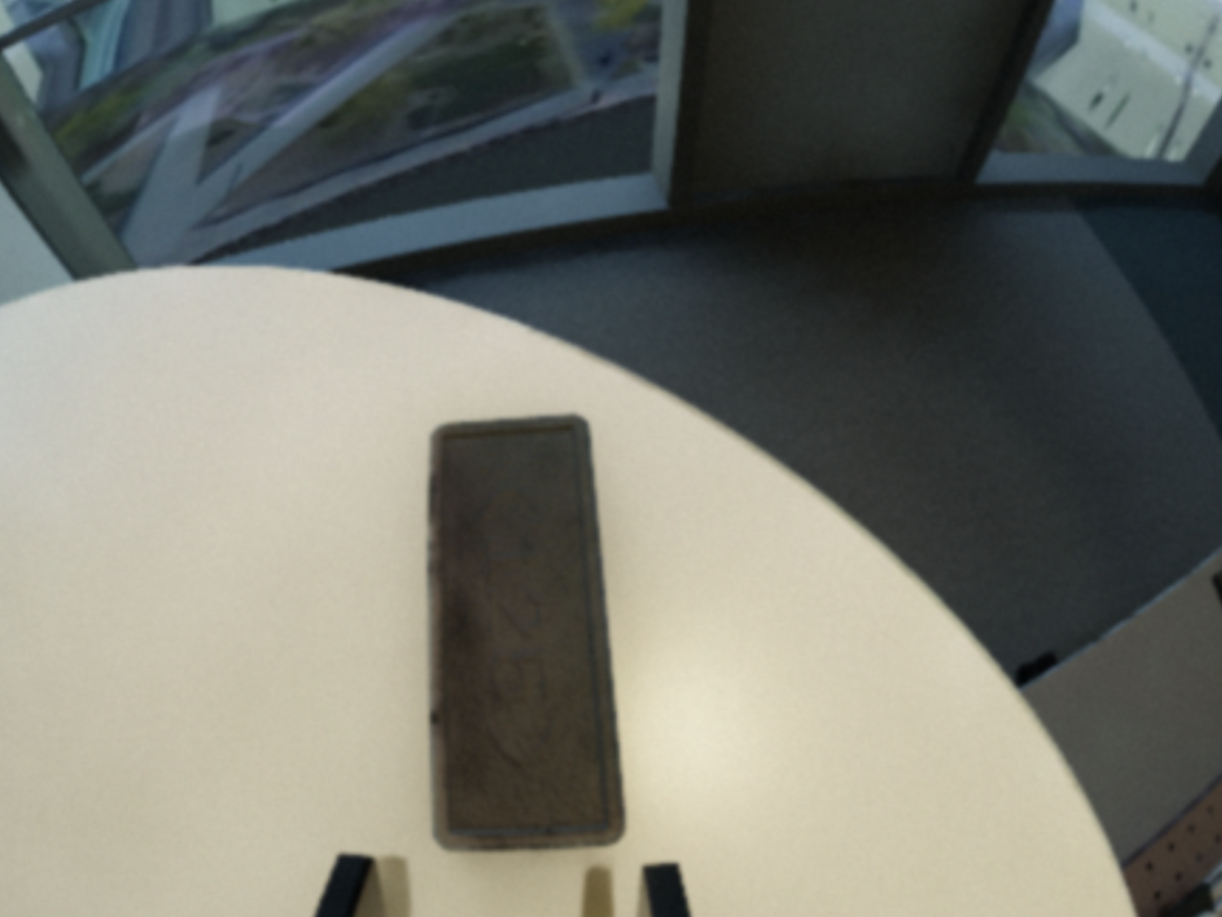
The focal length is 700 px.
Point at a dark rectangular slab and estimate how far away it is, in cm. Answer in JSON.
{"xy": [538, 550], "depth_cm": 19.4}
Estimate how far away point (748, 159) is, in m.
1.66
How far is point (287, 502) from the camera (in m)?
0.24
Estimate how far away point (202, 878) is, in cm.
17.4
